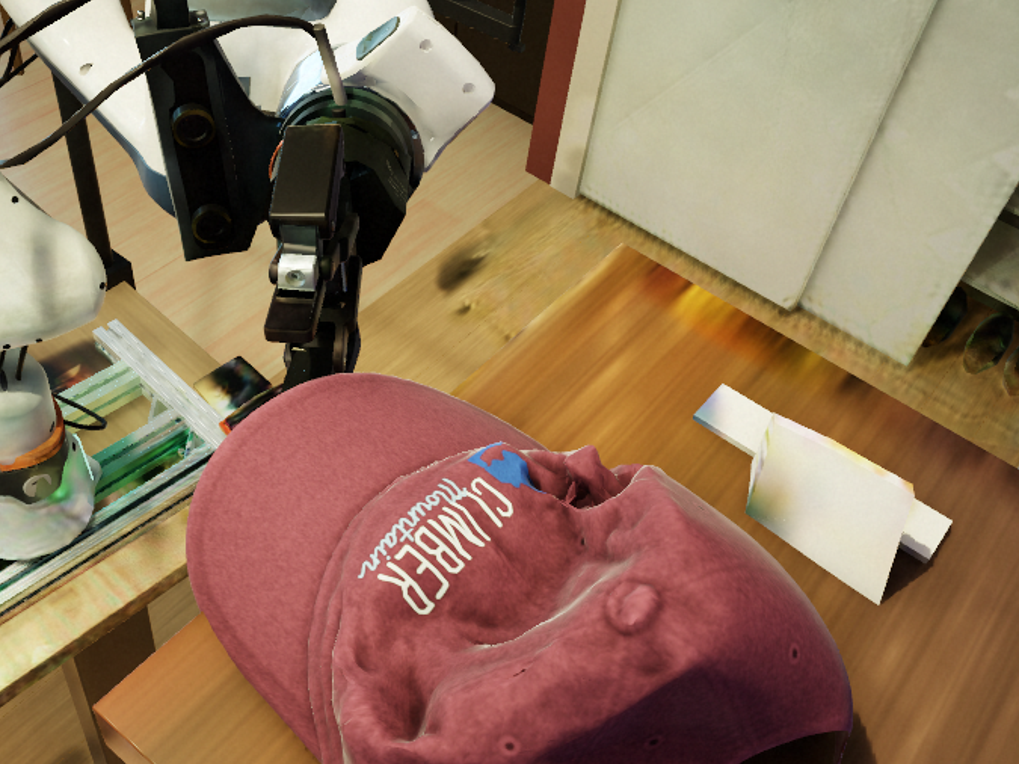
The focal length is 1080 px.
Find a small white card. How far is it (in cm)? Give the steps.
Pixel: (870, 502)
Opposite edges: (752, 464), (898, 546)
Span in the image = sqrt((898 - 752)^2 + (546 - 464)^2) = 167 px
Physical span ≈ 7.2 cm
Distance from the camera = focal length * physical span / span in the image = 1080 * 7.2 / 167 = 46.6 cm
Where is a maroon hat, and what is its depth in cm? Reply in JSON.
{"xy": [393, 588], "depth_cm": 38.5}
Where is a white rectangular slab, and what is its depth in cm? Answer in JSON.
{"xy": [723, 409], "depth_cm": 52.4}
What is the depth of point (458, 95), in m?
0.576
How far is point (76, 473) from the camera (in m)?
1.220
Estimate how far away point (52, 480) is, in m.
1.160
